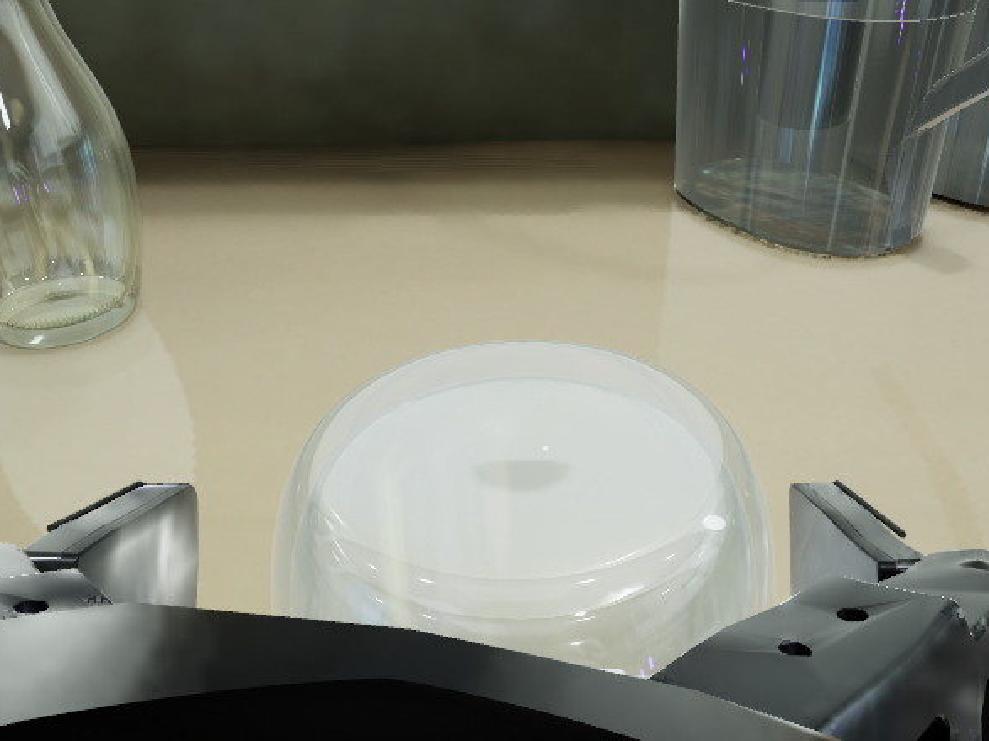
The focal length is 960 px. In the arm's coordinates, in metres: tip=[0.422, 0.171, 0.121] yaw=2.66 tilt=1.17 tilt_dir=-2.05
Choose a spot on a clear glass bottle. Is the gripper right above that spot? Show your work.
Clear glass bottle: at (49, 224)
Going straight down, the gripper lands: below the picture
Offset right in the picture ≈ -0.180 m
Offset up in the picture ≈ 0.219 m
Picture right, in the arm's axes = (cos(yaw), sin(yaw)) = (cos(2.66), sin(2.66)) = (-0.886, 0.463)
Picture up, in the arm's axes = (-sin(yaw), cos(yaw)) = (-0.463, -0.886)
Move = offset right × picture right + offset up × picture up = -0.180 × (-0.886, 0.463) + 0.219 × (-0.463, -0.886) = (0.058, -0.277) m
Goal = tip + move = (0.422, 0.171) + (0.058, -0.277) = (0.480, -0.106) m
Length of the move = √(0.058² + (-0.277)²) = 0.283 m
Lined up (within 0.02 m)? 0.283 ≥ 0.02, so no
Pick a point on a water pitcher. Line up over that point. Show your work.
Water pitcher: at (856, 19)
Going straight down, the gripper lands: below the picture
Offset right in the picture ≈ 0.143 m
Offset up in the picture ≈ 0.306 m
Picture right, in the arm's axes = (cos(yaw), sin(yaw)) = (cos(2.66), sin(2.66)) = (-0.886, 0.463)
Picture up, in the arm's axes = (-sin(yaw), cos(yaw)) = (-0.463, -0.886)
Move = offset right × picture right + offset up × picture up = 0.143 × (-0.886, 0.463) + 0.306 × (-0.463, -0.886) = (-0.268, -0.205) m
Goal = tip + move = (0.422, 0.171) + (-0.268, -0.205) = (0.154, -0.034) m
Length of the move = √((-0.268)² + (-0.205)²) = 0.337 m
Lined up before moving (within 0.02 m)? 0.337 ≥ 0.02, so no
